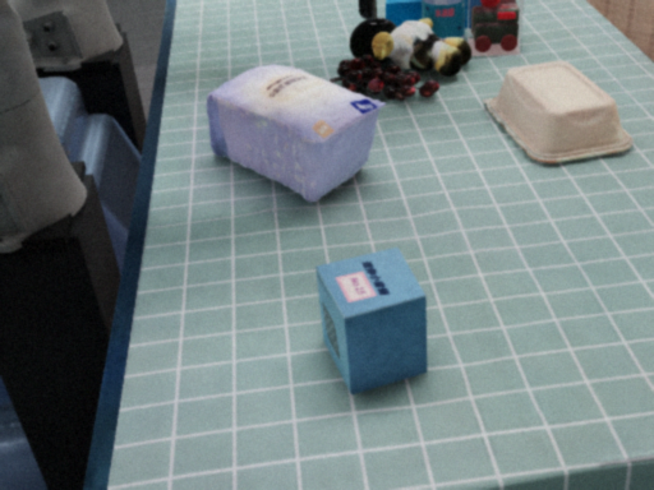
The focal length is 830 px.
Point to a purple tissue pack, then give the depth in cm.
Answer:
[299, 125], 87.7 cm

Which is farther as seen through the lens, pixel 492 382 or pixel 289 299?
pixel 289 299

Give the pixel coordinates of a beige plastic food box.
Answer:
(535, 105)

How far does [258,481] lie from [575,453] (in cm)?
23.7

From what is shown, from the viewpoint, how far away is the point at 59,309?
965 mm

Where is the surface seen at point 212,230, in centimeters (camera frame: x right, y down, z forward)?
(-12.4, -1.6, 89.7)

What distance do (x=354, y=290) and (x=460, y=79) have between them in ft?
1.967

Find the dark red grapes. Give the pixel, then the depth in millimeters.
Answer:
(397, 84), 1116 millimeters

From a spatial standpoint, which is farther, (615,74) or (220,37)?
(220,37)

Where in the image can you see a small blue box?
(376, 319)

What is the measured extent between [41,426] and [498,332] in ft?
2.101

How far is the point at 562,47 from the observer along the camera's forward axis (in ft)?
4.038

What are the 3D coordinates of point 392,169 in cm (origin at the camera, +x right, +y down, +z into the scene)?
(7.8, -9.0, 97.8)

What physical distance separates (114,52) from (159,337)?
73.7 cm

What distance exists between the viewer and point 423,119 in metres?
1.076

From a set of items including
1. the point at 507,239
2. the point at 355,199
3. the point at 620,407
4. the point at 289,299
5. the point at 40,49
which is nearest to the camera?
the point at 620,407

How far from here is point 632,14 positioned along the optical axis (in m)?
1.858

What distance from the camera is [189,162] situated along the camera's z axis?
1.026 m

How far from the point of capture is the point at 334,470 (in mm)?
619

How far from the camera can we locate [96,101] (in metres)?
1.353

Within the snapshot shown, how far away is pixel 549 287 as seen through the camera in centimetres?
77.6
